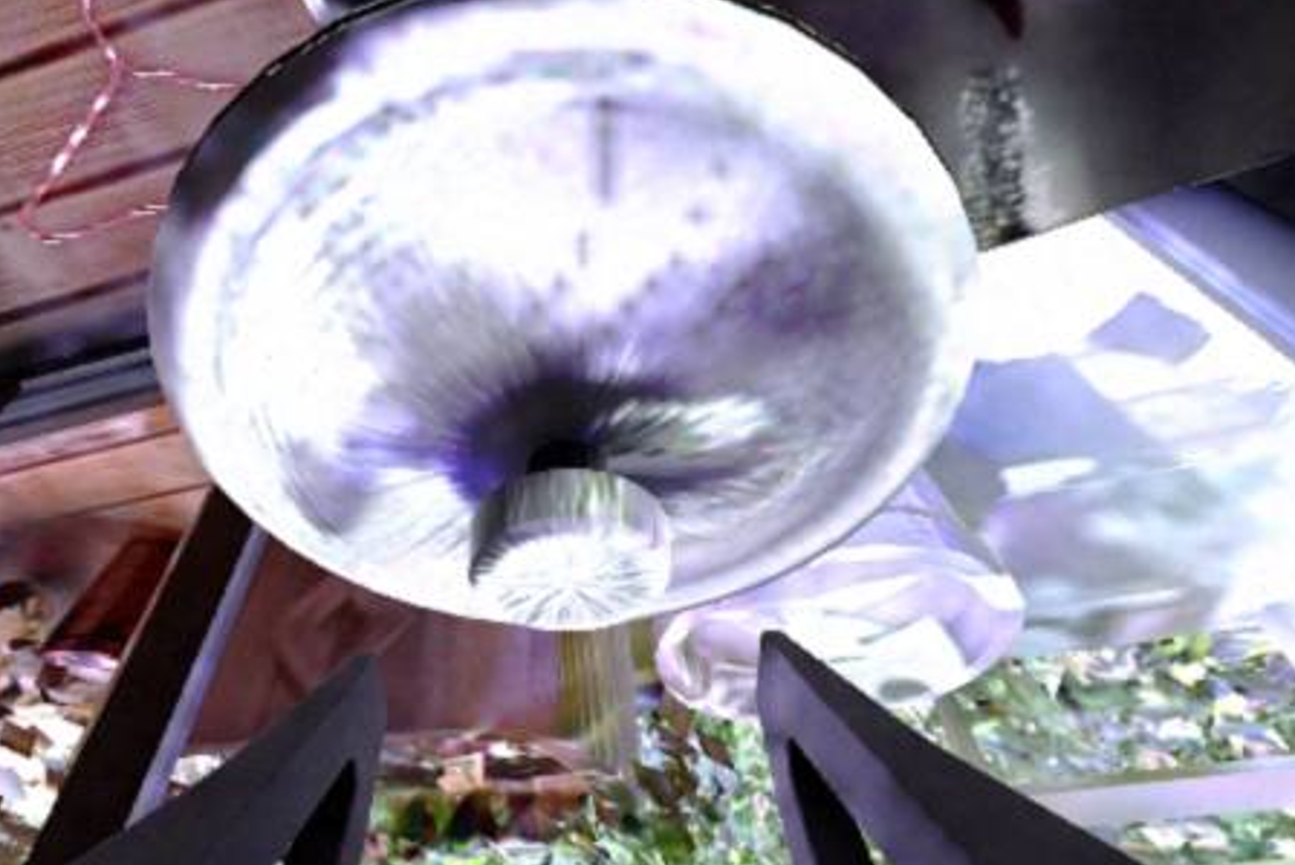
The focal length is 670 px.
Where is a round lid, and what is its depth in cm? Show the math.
Position in the image: (608, 374)
Edge pixels: (148, 303), (982, 303)
Size in the image = 982 - 148 = 834 px
Real size ≈ 17.0 cm
Distance = focal length × real size / size in the image = 670 × 17.0 / 834 = 13.7 cm
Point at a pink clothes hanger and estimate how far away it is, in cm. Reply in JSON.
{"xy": [85, 125], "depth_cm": 58.8}
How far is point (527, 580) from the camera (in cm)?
12.6
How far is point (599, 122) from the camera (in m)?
0.110
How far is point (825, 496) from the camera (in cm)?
17.4
